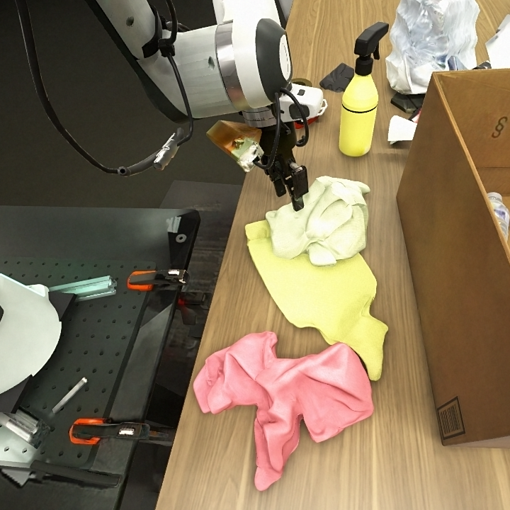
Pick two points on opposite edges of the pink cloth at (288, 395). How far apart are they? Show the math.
Actual span ≈ 17.6 cm
Edge pixels: (246, 335), (320, 441)
Apparent span = sqrt((320 - 246)^2 + (441 - 335)^2) = 129 px
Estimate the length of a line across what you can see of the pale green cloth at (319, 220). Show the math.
Actual span ≈ 19.9 cm
Edge pixels: (265, 217), (367, 224)
Apparent span = sqrt((367 - 265)^2 + (224 - 217)^2) = 102 px
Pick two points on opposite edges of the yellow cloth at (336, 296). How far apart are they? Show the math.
Actual span ≈ 32.6 cm
Edge pixels: (245, 231), (386, 332)
Apparent span = sqrt((386 - 245)^2 + (332 - 231)^2) = 173 px
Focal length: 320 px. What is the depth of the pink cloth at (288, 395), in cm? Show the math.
Distance = focal length * actual span / apparent span = 320 * 17.6 / 129 = 43.7 cm
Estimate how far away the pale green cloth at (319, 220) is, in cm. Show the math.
Distance = focal length * actual span / apparent span = 320 * 19.9 / 102 = 62.4 cm
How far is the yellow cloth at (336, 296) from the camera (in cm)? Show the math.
Distance = focal length * actual span / apparent span = 320 * 32.6 / 173 = 60.3 cm
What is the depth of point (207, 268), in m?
1.442
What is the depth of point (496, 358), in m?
0.303
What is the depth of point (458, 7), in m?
0.740
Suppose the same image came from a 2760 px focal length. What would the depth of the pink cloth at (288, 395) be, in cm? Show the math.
Distance = focal length * actual span / apparent span = 2760 * 17.6 / 129 = 376.6 cm
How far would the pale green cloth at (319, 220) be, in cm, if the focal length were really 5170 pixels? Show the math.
Distance = focal length * actual span / apparent span = 5170 * 19.9 / 102 = 1008.7 cm
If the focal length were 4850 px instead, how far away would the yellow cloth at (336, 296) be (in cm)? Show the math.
Distance = focal length * actual span / apparent span = 4850 * 32.6 / 173 = 913.9 cm
